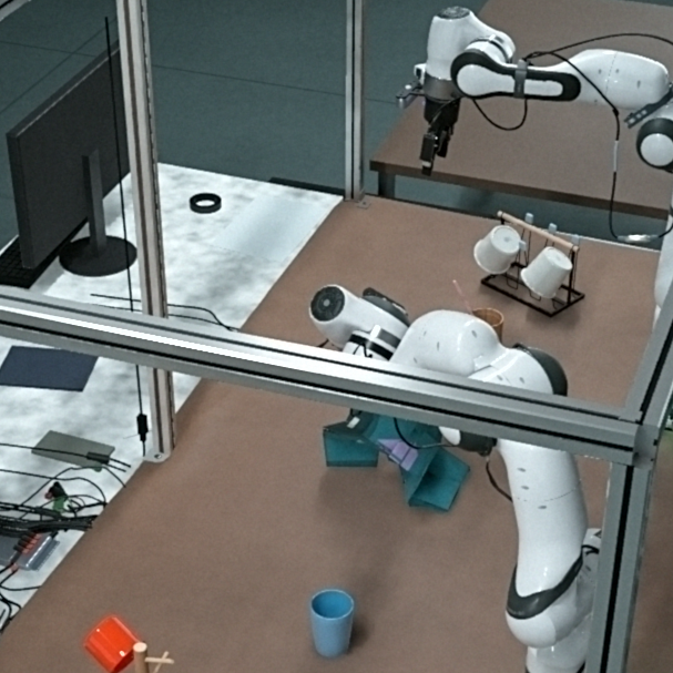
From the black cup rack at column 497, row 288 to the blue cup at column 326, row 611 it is 1.28 m.
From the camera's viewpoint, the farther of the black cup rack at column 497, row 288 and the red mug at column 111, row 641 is the black cup rack.
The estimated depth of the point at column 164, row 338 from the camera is 1.67 m.
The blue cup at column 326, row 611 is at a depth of 2.93 m.
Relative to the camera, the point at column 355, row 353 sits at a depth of 2.68 m.
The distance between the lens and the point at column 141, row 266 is 3.17 m.
